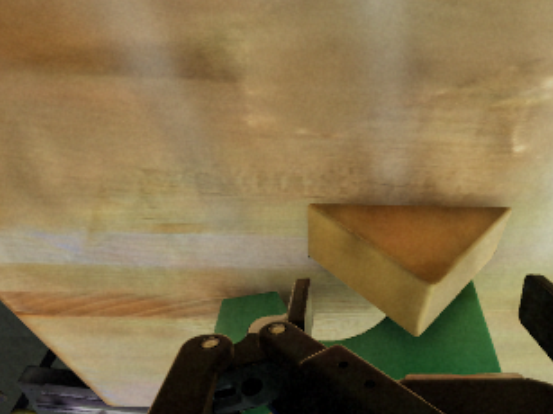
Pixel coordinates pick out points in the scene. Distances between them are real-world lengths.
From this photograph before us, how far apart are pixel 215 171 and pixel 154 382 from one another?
23.8cm

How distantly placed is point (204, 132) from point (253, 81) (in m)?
0.031

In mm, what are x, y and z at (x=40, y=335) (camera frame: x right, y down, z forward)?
(-163, 96, 292)

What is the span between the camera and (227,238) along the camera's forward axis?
0.205m

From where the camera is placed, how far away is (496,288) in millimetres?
204

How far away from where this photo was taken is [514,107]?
139 mm

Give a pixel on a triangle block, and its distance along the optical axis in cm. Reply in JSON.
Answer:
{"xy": [411, 272], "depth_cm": 14.1}

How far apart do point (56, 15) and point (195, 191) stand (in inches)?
3.03

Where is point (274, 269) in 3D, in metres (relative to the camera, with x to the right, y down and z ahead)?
(0.002, 0.038, 0.217)

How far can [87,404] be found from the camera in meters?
0.583

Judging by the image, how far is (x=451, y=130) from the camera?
5.86 inches

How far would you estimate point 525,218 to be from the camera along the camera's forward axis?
0.557 feet

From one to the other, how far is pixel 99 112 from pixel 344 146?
9.9cm

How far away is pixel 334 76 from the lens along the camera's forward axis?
0.144m

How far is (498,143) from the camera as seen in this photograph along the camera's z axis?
0.487 ft
